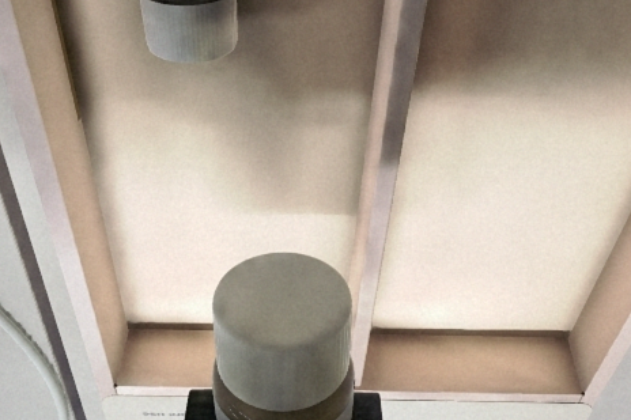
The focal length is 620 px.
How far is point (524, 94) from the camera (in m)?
0.170
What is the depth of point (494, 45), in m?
0.161
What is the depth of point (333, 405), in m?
0.096
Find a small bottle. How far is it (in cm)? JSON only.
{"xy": [257, 302], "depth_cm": 9.1}
